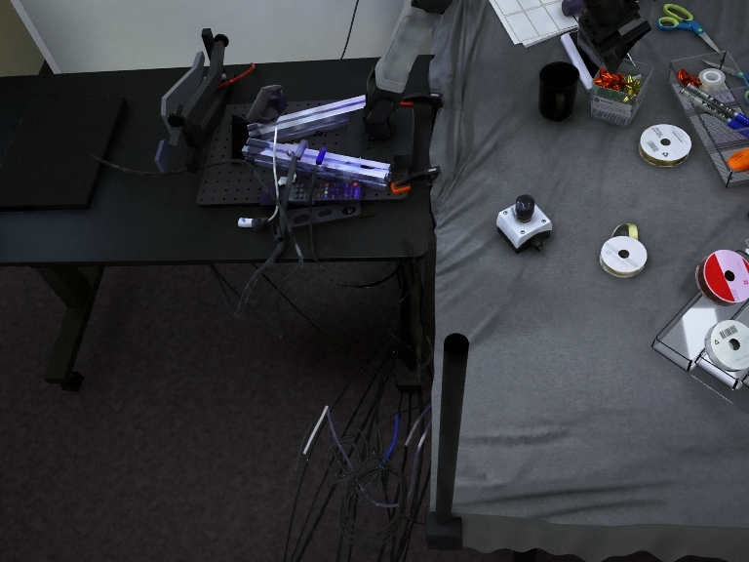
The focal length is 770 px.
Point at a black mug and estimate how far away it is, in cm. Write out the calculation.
Position in the image: (553, 103)
Endpoints: (556, 121), (560, 61)
Size in pixels = √((560 − 556)² + (121 − 61)²) = 60 px
True size ≈ 13.1 cm
Distance = focal length × true size / size in pixels = 770 × 13.1 / 60 = 168.1 cm
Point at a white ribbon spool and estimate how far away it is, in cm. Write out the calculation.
Position in the image: (666, 147)
Endpoints: (639, 145), (691, 145)
Size in pixels = 691 − 639 = 52 px
True size ≈ 10.3 cm
Distance = focal length × true size / size in pixels = 770 × 10.3 / 52 = 152.5 cm
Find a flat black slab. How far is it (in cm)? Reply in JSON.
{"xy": [57, 166], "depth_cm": 175.7}
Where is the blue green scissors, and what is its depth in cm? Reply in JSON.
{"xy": [678, 25], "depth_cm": 178.3}
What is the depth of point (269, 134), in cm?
169.3
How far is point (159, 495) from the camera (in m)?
2.071
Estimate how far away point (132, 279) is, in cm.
249.8
